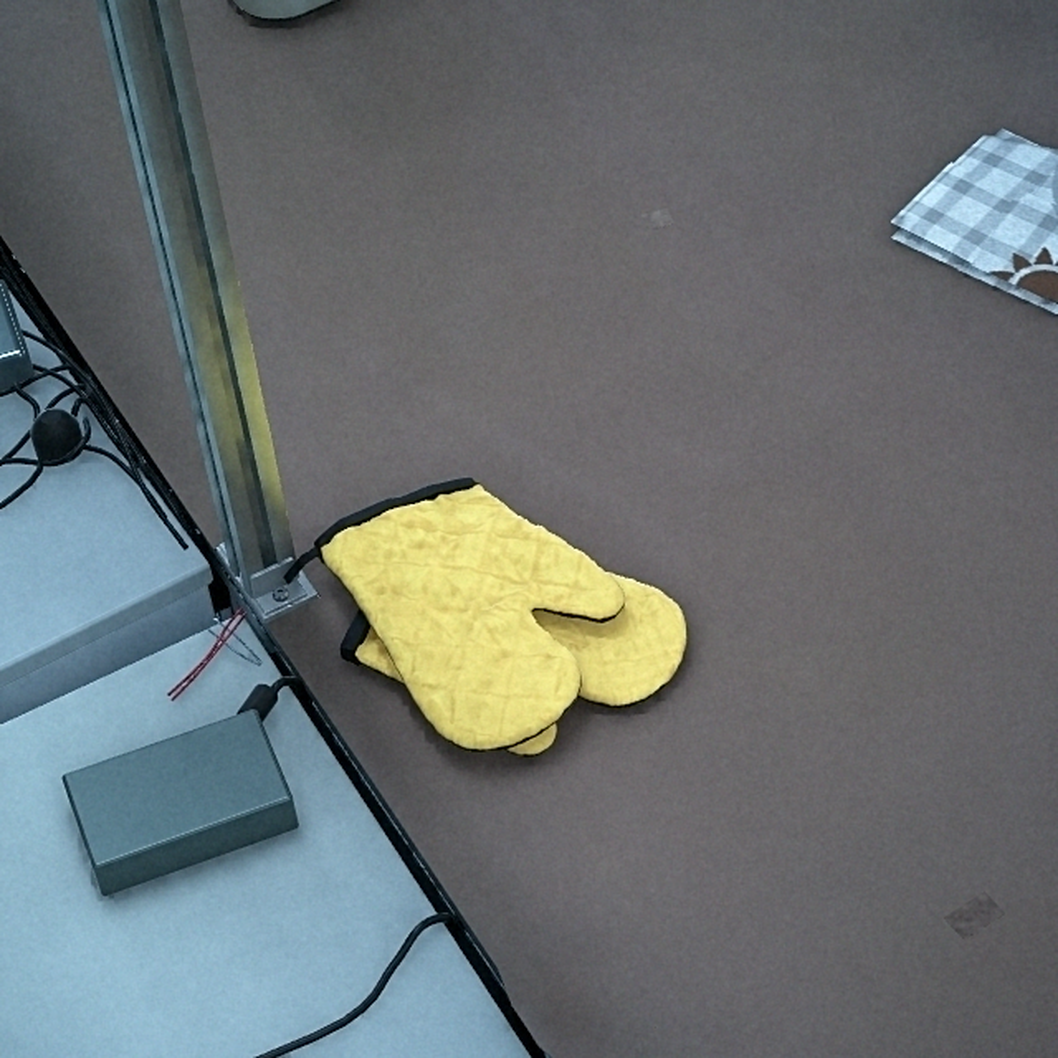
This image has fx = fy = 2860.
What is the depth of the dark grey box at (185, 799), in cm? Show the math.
Physical size ~ 14.0 cm
Edges: (81, 836), (279, 767)
Size in the image = sqrt((279 - 81)**2 + (836 - 767)**2) = 210 px
Distance from the camera = focal length * physical size / size in the image = 2860 * 14.0 / 210 = 190.7 cm
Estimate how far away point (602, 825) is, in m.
1.911
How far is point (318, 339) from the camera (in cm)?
223.7
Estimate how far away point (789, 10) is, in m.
2.460
